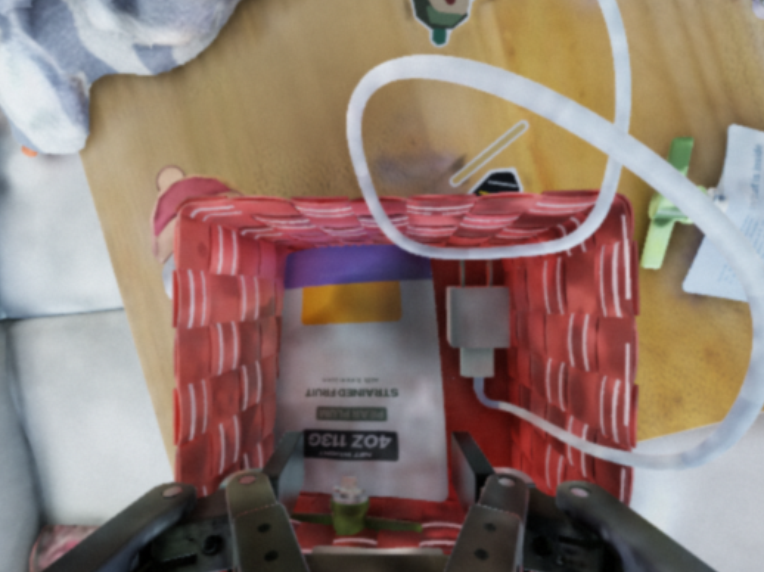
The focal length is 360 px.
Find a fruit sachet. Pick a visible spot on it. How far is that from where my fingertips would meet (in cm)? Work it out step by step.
Where the fingertips would meet: pixel (377, 450), depth ≈ 15.5 cm
Fruit sachet: pixel (370, 294), depth ≈ 15.8 cm
Forward = object depth - fingertip depth = 15.8 - 15.5 = 0.3 cm
Right of the fingertips ≈ -0.3 cm
Down from the fingertips ≈ -6.8 cm
Straight-line distance = sqrt(forward^2 + right^2 + down^2) = sqrt(0.3^2 + (-0.3)^2 + (-6.8)^2) = 6.8 cm
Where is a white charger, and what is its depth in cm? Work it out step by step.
Position in the image: (477, 335)
Edge pixels: (447, 318), (509, 318)
Span in pixels = 509 - 447 = 62 px
Physical span ≈ 2.7 cm
Depth = focal length * physical span / span in pixels = 360 * 2.7 / 62 = 15.7 cm
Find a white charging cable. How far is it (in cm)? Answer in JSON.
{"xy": [664, 176], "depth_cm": 5.2}
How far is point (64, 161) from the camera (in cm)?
76.5
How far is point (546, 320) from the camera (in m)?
0.139
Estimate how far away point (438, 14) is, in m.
0.188
